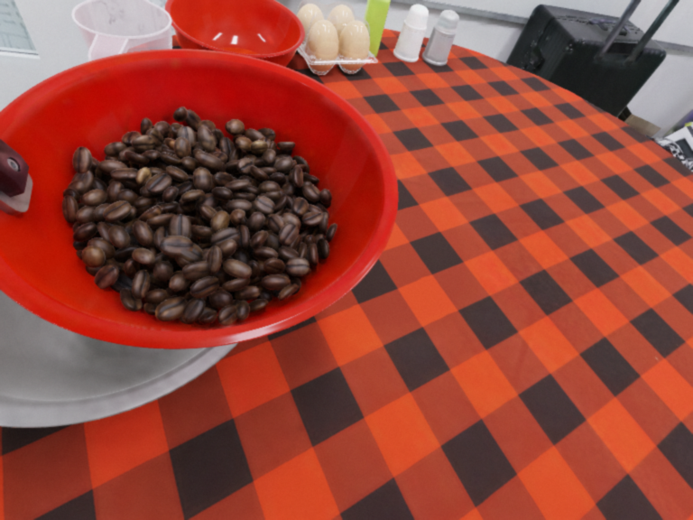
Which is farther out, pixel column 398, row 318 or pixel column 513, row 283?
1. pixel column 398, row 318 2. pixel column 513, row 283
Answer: 2
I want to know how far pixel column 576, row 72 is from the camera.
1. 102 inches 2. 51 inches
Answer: 2
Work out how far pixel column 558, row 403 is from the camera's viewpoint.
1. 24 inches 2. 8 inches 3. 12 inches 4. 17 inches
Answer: 3
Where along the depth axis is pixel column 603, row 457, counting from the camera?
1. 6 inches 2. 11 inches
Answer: 2
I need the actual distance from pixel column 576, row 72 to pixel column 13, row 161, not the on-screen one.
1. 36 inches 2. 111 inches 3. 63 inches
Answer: 3
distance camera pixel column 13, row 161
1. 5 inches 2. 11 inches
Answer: 1
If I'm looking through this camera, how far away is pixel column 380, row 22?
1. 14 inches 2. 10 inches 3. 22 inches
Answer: 3
